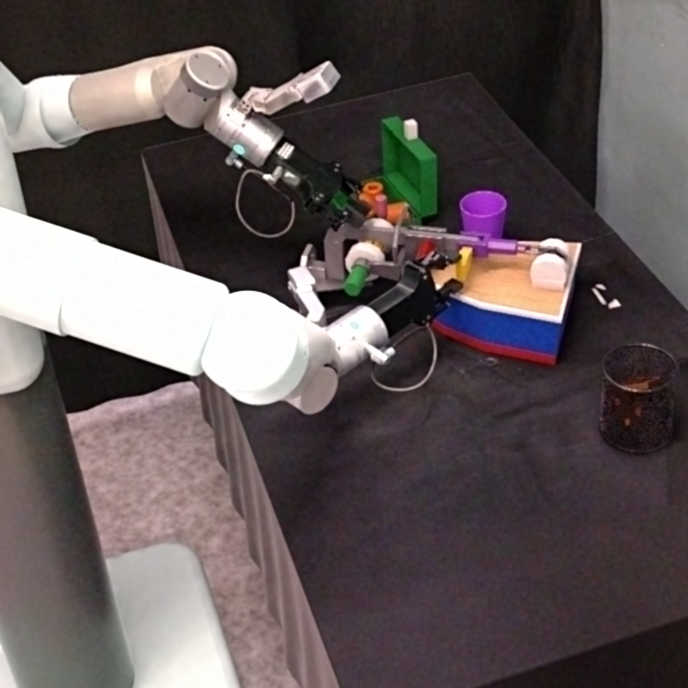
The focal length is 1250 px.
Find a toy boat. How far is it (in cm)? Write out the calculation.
Location: (509, 314)
Edge pixels: (493, 351), (516, 241)
Span in pixels = √((516 - 493)² + (351 - 241)²) = 112 px
Real span ≈ 14.5 cm
Depth = focal length × real span / span in pixels = 1250 × 14.5 / 112 = 161.8 cm
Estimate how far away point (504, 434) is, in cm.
148.8
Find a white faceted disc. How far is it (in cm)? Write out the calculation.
Location: (370, 251)
Edge pixels: (345, 260), (379, 249)
Span in pixels = √((379 - 345)² + (260 - 249)²) = 36 px
Real span ≈ 4.6 cm
Depth = focal length × real span / span in pixels = 1250 × 4.6 / 36 = 159.7 cm
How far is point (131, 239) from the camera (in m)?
2.470
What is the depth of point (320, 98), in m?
2.424
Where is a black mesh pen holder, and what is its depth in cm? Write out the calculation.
Location: (654, 441)
Edge pixels: (636, 453), (641, 343)
Span in pixels = √((641 - 636)² + (453 - 343)²) = 110 px
Real span ≈ 12.8 cm
Depth = focal length × real span / span in pixels = 1250 × 12.8 / 110 = 145.5 cm
